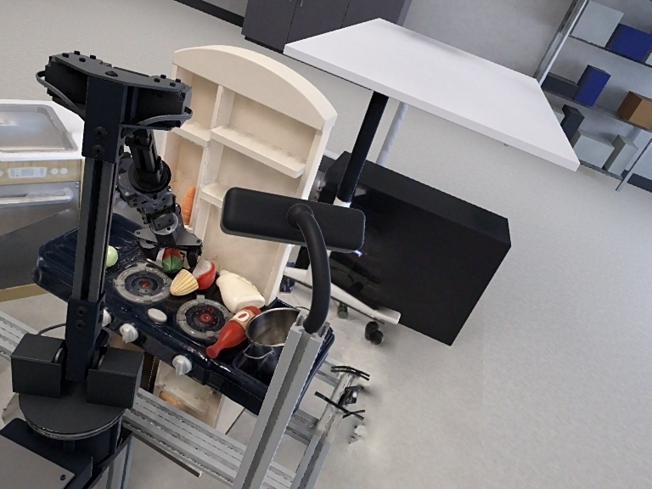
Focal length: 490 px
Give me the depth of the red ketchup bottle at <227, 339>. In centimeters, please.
67.8 cm.
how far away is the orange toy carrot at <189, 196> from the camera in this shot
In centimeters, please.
74.7 cm.
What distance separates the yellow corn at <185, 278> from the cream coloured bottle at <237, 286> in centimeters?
7.8 cm.
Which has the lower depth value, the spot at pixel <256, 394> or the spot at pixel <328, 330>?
The spot at pixel <256, 394>.
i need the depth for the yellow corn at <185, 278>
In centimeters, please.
73.8 cm.
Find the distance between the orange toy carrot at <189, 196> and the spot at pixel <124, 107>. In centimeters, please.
38.5 cm.
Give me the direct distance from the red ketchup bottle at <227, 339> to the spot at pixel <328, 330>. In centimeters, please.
18.3 cm.
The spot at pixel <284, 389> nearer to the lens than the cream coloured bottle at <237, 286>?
Yes.
